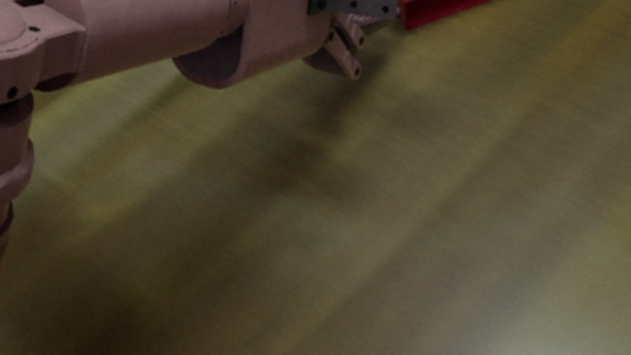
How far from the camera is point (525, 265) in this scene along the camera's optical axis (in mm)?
479

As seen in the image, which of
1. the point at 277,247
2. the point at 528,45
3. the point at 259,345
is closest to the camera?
the point at 259,345

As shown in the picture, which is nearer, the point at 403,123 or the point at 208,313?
the point at 208,313

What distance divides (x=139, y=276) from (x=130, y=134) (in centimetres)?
11.3

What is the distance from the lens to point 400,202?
519mm

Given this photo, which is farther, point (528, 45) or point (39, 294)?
point (528, 45)

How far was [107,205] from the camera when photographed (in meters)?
0.55

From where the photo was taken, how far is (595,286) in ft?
1.53

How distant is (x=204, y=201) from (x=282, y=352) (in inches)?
4.56

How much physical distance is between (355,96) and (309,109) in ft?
0.10

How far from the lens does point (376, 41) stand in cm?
61.6

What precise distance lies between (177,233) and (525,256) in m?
0.19

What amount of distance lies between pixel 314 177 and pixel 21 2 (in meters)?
0.25

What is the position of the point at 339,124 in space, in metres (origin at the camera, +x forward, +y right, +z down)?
(0.567, 0.015, -0.032)

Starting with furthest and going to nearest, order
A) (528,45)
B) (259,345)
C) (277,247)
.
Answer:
(528,45), (277,247), (259,345)

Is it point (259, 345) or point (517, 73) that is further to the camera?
point (517, 73)

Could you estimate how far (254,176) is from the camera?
21.56 inches

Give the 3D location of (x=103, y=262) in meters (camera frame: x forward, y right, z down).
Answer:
(0.519, -0.117, 0.047)

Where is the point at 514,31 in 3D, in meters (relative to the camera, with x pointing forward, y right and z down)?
(0.605, 0.131, -0.096)

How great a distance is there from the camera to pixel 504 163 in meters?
0.53

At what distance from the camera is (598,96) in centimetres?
55.4

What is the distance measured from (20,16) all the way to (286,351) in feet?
0.74

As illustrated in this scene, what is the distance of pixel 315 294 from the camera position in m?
0.48
